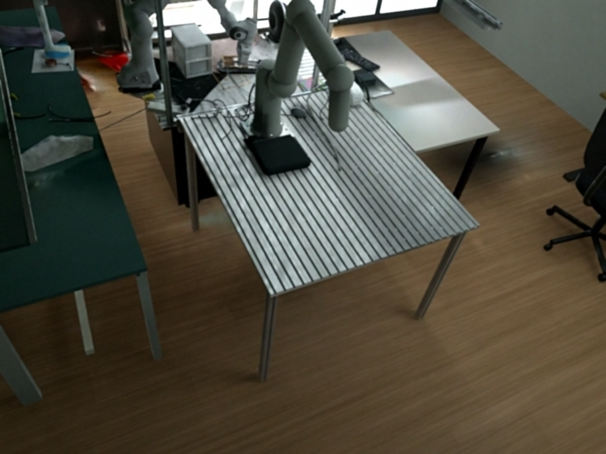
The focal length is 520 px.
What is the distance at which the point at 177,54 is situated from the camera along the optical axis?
119.67 inches

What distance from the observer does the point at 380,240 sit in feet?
7.31

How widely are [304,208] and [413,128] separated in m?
1.00

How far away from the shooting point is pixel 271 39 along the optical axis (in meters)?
3.39

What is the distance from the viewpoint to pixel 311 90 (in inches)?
115.07

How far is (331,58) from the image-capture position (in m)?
1.86

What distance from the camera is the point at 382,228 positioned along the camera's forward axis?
2280 mm

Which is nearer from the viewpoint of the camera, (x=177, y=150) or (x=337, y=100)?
(x=337, y=100)

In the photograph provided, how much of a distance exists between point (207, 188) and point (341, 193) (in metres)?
1.14

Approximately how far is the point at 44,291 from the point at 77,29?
9.869 feet

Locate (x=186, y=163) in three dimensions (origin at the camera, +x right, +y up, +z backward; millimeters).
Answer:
(-681, 370, -3010)

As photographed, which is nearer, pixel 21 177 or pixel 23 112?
pixel 21 177

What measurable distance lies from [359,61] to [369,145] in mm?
920

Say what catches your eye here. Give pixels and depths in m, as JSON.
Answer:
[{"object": "black case", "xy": [266, 153], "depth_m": 2.465}, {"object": "white plastic drawer box", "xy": [197, 57], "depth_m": 2.983}, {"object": "crumpled paper", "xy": [55, 148], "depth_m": 2.466}, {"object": "desk lamp", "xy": [57, 52], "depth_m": 3.007}]

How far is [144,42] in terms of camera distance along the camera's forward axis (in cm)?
265.3

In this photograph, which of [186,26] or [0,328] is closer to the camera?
[0,328]

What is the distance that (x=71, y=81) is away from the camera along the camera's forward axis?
2871mm

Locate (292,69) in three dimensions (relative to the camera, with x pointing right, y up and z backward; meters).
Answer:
(-0.044, 0.674, -2.210)
